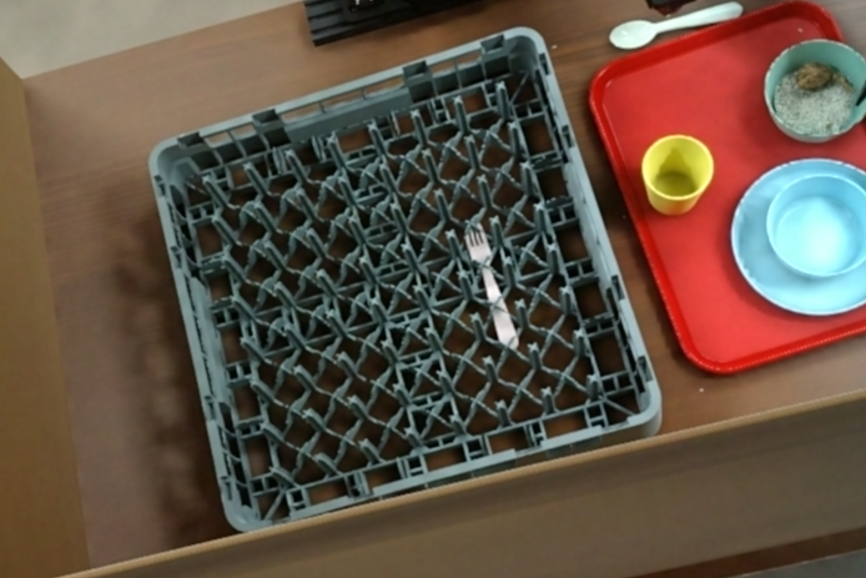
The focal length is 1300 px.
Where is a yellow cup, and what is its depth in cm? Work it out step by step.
Location: (683, 165)
Opposite edges: (677, 136), (677, 214)
Span in pixels = 214 − 136 = 78 px
True span ≈ 9.4 cm
Distance from the camera = focal length × true span / span in pixels = 1300 × 9.4 / 78 = 156.7 cm
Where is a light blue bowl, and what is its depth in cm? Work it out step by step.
Location: (837, 235)
Opposite edges: (806, 176), (839, 274)
Span in pixels = √((839 − 806)² + (274 − 176)²) = 103 px
True span ≈ 11.7 cm
Distance from the camera = focal length × true span / span in pixels = 1300 × 11.7 / 103 = 147.7 cm
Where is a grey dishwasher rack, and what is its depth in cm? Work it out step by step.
Location: (200, 313)
Opposite edges: (186, 326), (603, 228)
Span in pixels = √((603 − 186)² + (326 − 228)²) = 428 px
True span ≈ 50.1 cm
Distance from the camera = focal length × true span / span in pixels = 1300 × 50.1 / 428 = 152.2 cm
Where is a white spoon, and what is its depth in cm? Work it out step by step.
Location: (635, 29)
Opposite edges: (611, 40), (742, 7)
Span in pixels = √((742 − 611)² + (40 − 7)²) = 135 px
True span ≈ 16.1 cm
Distance from the camera = focal length × true span / span in pixels = 1300 × 16.1 / 135 = 155.0 cm
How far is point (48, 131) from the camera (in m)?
1.729
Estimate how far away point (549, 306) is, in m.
1.544
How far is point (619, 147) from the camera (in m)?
1.571
